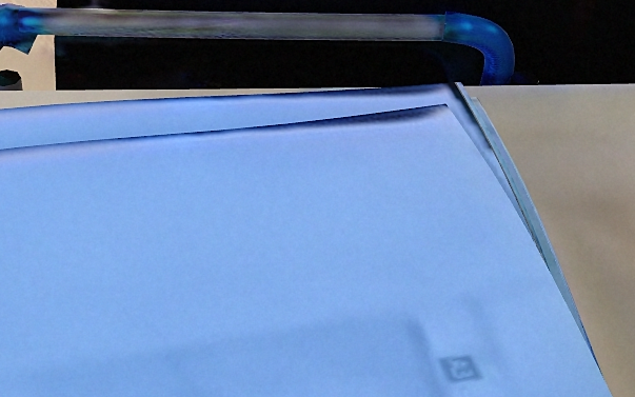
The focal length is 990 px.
Pick the nearer of the spot at x=215, y=171 and the spot at x=618, y=60. Answer: the spot at x=215, y=171
Which one's further back, the spot at x=319, y=241 or the spot at x=461, y=95? Answer: the spot at x=461, y=95
Work out how far the spot at x=78, y=186 is from the camera's viewpoint. A rough figure will do. Answer: approximately 46 centimetres
If I'm looking through this camera, how far away is the spot at x=613, y=60? A rough figure will do. Answer: approximately 89 centimetres
Can you tell how far the spot at x=144, y=265 is from the camera? A rough figure will do. Answer: approximately 43 centimetres
The spot at x=319, y=241 and the spot at x=215, y=171: distance? A rough figure will do. Answer: approximately 7 centimetres
Tell me the distance between the spot at x=618, y=60 and the spot at x=144, y=265. A rough figure will do. Answer: approximately 59 centimetres
